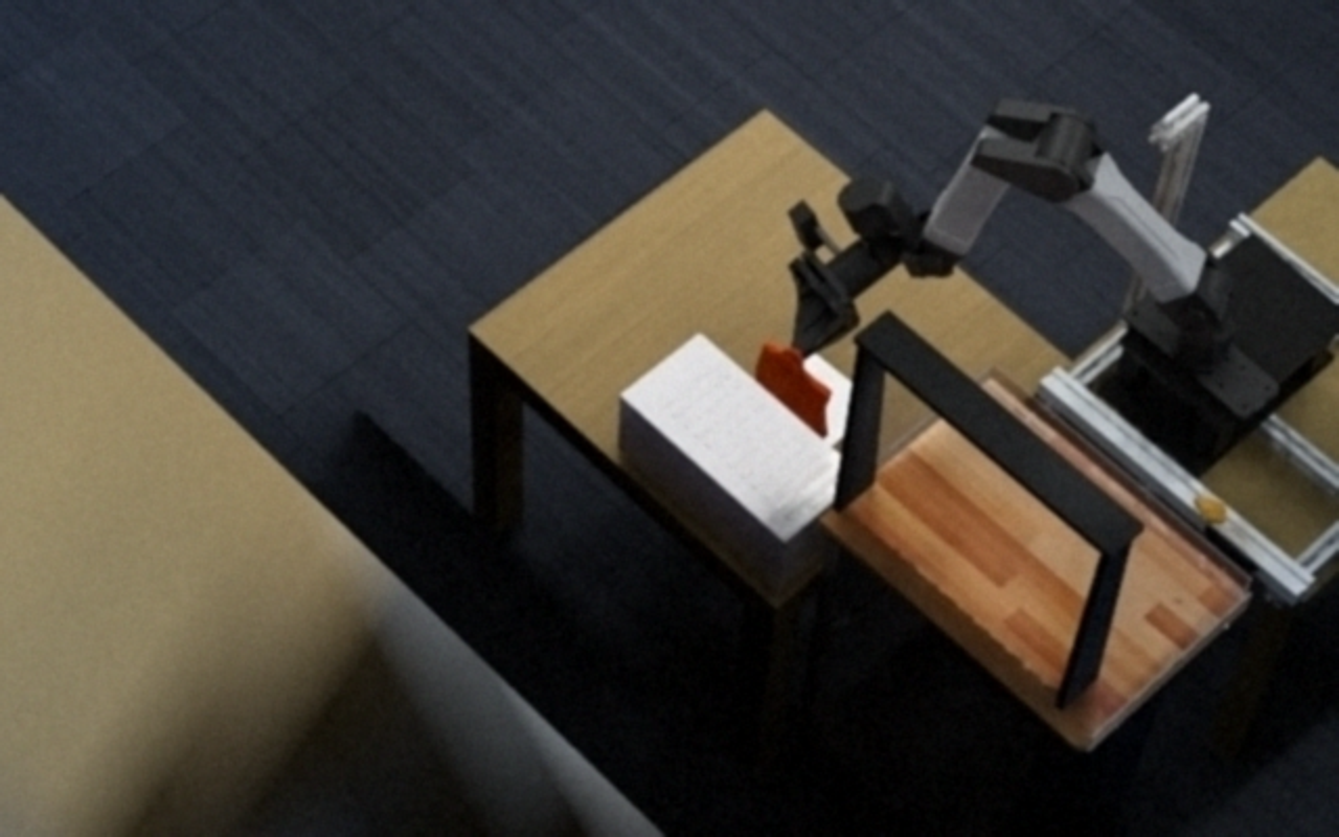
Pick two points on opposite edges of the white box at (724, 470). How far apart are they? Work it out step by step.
True size ≈ 17.7 cm
Edges: (688, 511), (783, 406)
Size in the image = √((783 − 688)² + (511 − 406)²) = 142 px
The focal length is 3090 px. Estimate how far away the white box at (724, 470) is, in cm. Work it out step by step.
Depth = focal length × true size / size in the image = 3090 × 17.7 / 142 = 385.2 cm
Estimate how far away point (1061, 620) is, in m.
3.552
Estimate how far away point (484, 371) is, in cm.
396.3
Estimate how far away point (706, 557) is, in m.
3.781
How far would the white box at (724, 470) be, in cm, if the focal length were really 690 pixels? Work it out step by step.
Depth = focal length × true size / size in the image = 690 × 17.7 / 142 = 86.0 cm
